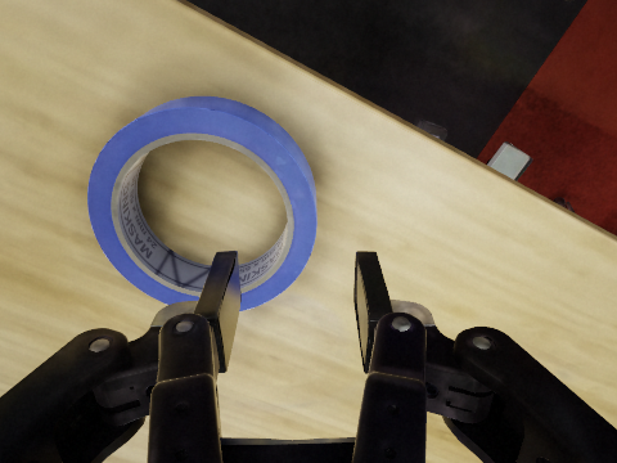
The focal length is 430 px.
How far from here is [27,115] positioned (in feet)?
0.64

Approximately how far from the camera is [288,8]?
0.91 meters

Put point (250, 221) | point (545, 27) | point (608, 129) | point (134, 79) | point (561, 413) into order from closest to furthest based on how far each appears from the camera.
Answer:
point (561, 413) → point (134, 79) → point (250, 221) → point (545, 27) → point (608, 129)

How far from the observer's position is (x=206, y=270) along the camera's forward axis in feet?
0.74

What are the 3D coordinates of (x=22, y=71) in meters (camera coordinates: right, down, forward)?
(-0.125, -0.070, 0.186)

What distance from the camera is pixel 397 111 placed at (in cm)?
100.4

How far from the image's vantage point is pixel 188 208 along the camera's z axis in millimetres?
216

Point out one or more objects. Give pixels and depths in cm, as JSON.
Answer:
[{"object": "blue masking tape", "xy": [136, 260], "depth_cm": 20.0}]

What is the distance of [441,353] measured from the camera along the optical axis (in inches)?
4.11

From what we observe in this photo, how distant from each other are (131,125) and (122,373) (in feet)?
0.36

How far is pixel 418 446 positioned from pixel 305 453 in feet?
0.07

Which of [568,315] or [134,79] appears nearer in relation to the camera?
[134,79]

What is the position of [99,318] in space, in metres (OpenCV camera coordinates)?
(-0.122, 0.051, 0.248)

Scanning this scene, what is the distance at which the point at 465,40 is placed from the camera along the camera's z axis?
93.1cm

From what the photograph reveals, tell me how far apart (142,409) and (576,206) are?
1254mm

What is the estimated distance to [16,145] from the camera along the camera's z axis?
0.20 meters

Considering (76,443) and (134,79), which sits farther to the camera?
(134,79)

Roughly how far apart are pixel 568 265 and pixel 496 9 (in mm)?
871
